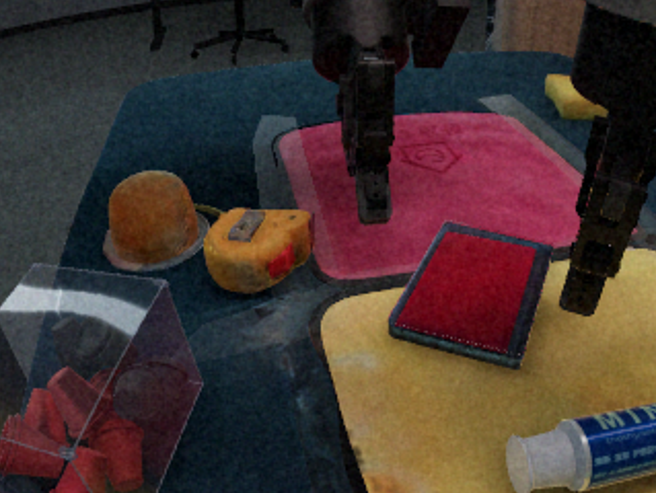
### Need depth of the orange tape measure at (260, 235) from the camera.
0.415 metres

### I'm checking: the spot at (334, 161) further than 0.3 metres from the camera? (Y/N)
Y

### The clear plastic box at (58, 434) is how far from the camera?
0.217 metres

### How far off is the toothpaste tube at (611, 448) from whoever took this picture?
0.238 metres

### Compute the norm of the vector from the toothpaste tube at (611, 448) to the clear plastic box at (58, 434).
0.241 metres

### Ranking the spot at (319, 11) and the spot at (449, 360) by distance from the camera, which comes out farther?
the spot at (319, 11)

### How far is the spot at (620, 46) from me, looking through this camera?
0.233 metres

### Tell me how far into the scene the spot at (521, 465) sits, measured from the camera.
0.247 metres

